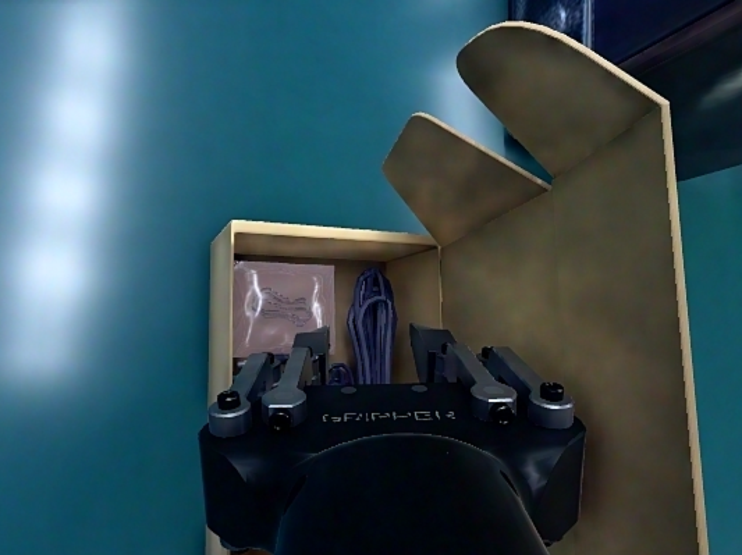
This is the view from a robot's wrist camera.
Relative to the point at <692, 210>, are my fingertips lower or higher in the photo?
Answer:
Lower
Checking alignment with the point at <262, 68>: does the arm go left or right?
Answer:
Left
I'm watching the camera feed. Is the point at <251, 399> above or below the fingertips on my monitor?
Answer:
Below
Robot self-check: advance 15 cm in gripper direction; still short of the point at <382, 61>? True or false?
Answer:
False
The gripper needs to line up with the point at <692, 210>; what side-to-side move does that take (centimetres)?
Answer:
27.6 cm to the right
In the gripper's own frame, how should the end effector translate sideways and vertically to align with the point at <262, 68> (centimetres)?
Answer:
5.6 cm to the left, 12.8 cm up
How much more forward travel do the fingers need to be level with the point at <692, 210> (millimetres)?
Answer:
Roughly 185 mm
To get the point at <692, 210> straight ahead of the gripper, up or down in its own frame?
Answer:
Up
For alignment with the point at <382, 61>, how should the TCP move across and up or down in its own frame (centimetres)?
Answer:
1.1 cm to the right, 13.9 cm up
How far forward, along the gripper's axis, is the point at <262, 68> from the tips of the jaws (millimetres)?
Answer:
Roughly 62 mm
